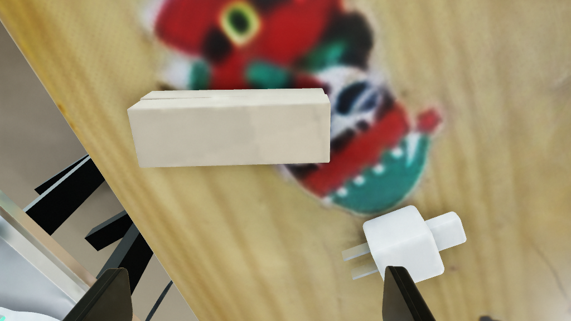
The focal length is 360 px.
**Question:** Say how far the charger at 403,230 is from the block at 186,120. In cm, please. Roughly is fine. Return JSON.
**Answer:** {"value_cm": 11}

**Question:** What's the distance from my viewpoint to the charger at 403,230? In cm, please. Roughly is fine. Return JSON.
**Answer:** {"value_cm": 16}

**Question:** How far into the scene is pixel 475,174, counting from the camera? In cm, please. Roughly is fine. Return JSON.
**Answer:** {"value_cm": 17}

